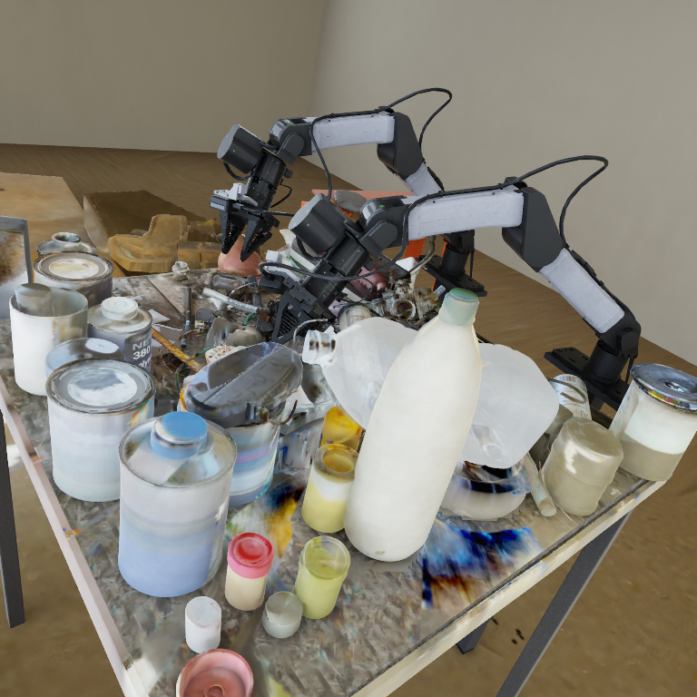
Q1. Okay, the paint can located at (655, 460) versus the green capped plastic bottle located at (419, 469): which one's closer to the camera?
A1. The green capped plastic bottle

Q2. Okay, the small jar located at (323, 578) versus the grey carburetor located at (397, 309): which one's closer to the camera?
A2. The small jar

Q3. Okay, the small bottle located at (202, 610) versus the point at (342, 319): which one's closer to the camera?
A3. The small bottle located at (202, 610)

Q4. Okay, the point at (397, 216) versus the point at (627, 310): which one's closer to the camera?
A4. The point at (397, 216)

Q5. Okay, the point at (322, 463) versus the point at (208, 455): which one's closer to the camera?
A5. The point at (208, 455)

